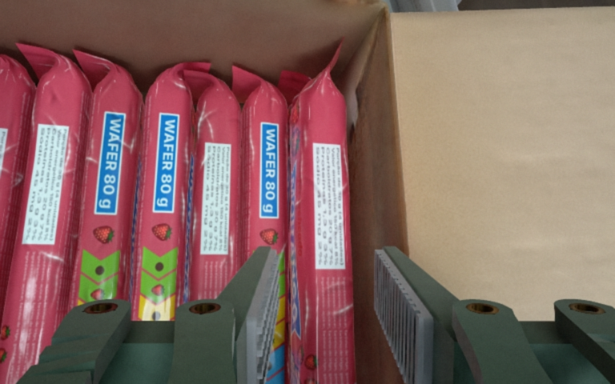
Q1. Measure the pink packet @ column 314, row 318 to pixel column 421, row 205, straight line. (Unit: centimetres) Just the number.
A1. 7.4

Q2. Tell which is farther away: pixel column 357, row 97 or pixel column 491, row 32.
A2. pixel column 357, row 97

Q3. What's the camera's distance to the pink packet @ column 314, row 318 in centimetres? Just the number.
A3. 21.9

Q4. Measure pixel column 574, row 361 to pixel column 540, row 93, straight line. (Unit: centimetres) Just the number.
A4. 16.4

